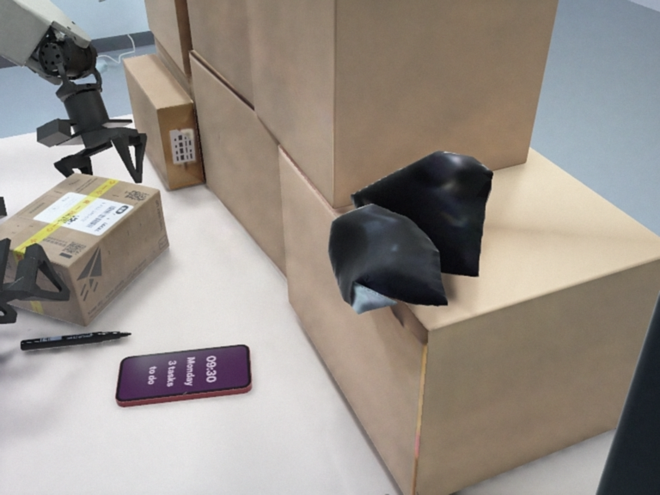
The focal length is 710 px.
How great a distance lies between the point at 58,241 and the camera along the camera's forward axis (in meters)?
0.91

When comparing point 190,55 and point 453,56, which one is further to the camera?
point 190,55

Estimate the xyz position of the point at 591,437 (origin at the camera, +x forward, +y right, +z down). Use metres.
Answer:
(0.764, 0.282, 0.205)

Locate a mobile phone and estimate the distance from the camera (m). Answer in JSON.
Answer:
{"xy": [213, 363], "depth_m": 0.854}

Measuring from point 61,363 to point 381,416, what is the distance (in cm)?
41.4

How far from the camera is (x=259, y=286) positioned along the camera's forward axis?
0.99 metres

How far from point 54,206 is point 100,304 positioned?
0.16 m

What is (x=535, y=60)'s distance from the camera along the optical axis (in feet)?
2.28

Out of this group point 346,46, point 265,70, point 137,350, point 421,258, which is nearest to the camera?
point 421,258

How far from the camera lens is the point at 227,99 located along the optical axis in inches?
38.76

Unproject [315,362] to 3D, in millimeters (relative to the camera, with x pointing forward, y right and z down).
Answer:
(865, -17, 140)

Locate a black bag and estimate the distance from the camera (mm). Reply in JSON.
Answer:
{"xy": [415, 215], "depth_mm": 615}

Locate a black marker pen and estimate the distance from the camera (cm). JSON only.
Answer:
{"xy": [27, 343], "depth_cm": 88.2}

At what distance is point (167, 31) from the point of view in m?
1.18

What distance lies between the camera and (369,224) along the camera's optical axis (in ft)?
2.04

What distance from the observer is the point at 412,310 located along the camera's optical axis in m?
0.58

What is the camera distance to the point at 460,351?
59.0 cm

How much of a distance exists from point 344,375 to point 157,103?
1.899 ft

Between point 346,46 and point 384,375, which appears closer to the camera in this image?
point 346,46

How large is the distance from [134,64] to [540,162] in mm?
788

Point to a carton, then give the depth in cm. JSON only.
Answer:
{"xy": [161, 104], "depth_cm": 112.9}
